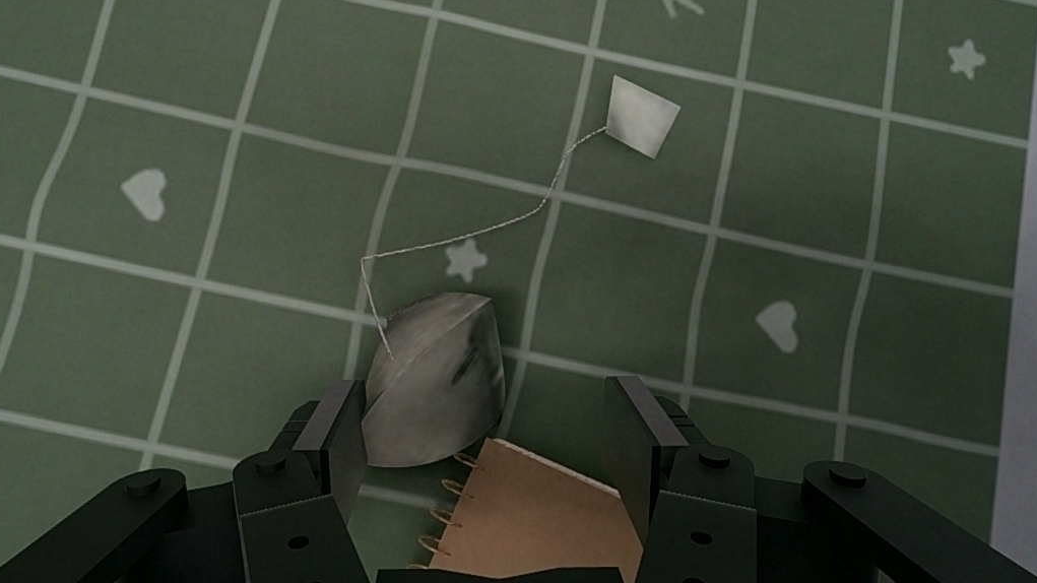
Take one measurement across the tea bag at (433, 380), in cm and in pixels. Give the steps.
Real size: about 4.4 cm
Edges: (433, 294), (433, 462)
Size in the image = 462 - 294 = 168 px
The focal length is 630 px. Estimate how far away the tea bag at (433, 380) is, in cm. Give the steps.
Depth = focal length * real size / size in the image = 630 * 4.4 / 168 = 16.5 cm
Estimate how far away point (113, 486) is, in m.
0.100
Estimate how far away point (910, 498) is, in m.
0.092
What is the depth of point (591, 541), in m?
0.169
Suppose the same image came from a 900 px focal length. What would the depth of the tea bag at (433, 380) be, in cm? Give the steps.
Depth = focal length * real size / size in the image = 900 * 4.4 / 168 = 23.6 cm
